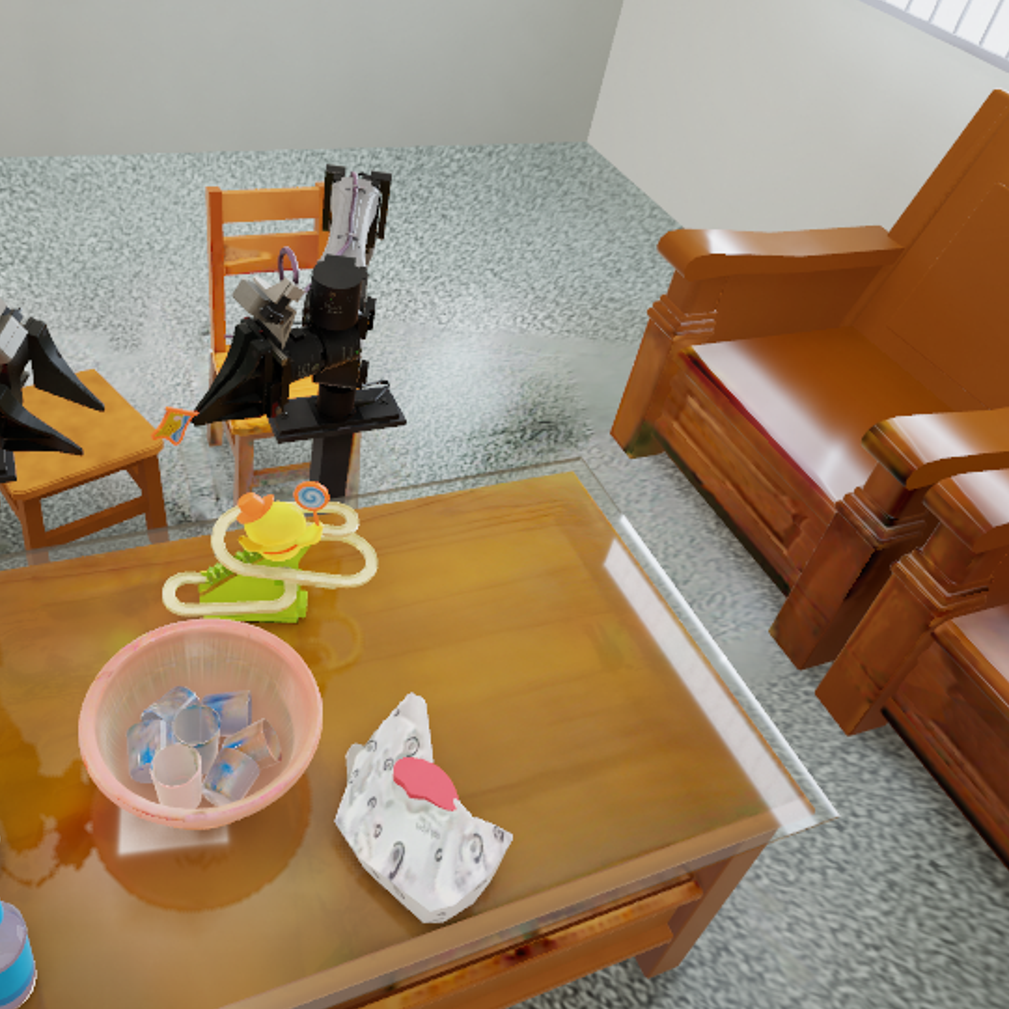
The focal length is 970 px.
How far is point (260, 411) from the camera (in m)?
1.113
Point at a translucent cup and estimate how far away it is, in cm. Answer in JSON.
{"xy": [262, 732], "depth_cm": 108.8}
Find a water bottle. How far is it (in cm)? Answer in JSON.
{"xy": [2, 980], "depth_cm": 85.6}
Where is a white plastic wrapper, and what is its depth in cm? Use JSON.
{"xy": [401, 840], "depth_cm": 104.0}
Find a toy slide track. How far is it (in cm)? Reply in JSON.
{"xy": [256, 577], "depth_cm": 124.5}
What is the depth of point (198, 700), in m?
1.139
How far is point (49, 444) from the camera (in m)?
1.003
